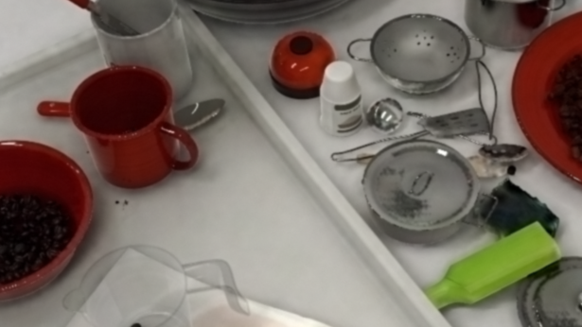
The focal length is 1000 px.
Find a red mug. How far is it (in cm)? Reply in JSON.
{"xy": [114, 98], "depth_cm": 93.5}
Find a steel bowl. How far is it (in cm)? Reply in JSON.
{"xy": [409, 72], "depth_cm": 99.7}
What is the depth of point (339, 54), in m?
1.03
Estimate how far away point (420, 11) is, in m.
1.06
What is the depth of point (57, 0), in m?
1.10
